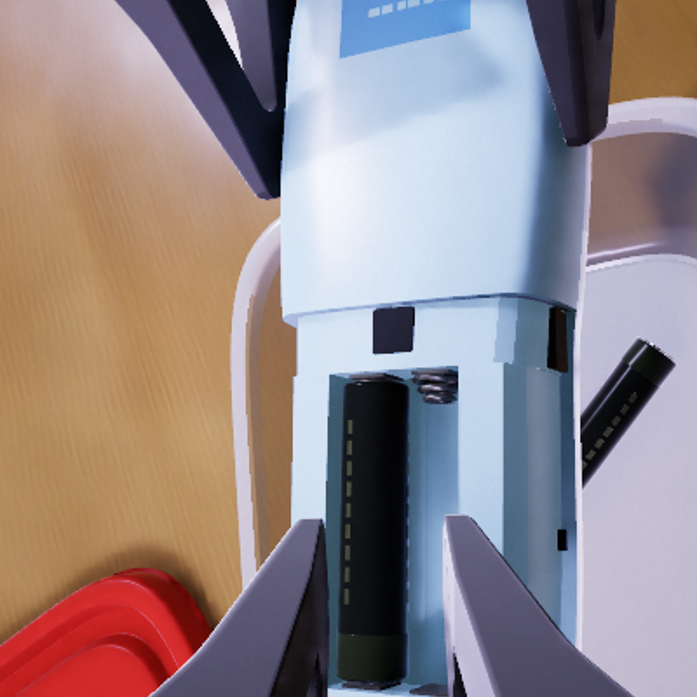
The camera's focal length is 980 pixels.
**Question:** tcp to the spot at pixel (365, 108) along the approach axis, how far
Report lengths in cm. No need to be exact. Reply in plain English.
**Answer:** The axial distance from the jaws to the spot at pixel (365, 108) is 7 centimeters.

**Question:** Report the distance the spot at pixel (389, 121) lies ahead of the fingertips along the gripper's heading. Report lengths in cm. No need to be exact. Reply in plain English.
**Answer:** Projected onto the approach axis, the distance from the fingertips to the spot at pixel (389, 121) comes to 6 centimeters.

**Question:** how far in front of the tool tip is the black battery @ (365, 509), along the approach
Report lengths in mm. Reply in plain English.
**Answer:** The approach depth from the fingertips to the black battery @ (365, 509) is about 24 millimeters.

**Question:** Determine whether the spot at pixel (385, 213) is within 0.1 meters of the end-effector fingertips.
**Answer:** yes

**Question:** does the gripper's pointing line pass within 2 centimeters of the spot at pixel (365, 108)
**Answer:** no

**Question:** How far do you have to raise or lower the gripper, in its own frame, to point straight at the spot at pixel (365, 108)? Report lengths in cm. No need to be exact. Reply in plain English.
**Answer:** The up/down offset of the spot at pixel (365, 108) from the tool axis, in the gripper's own frame, is 3 centimeters up.

